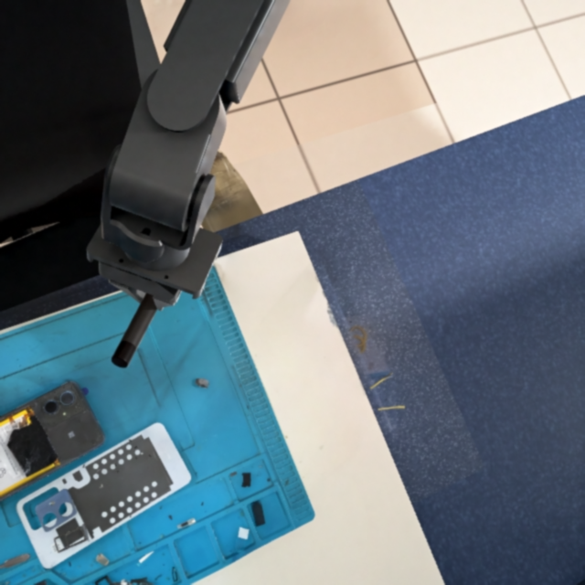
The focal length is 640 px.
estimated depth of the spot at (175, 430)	27in
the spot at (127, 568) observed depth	25in
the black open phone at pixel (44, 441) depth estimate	25in
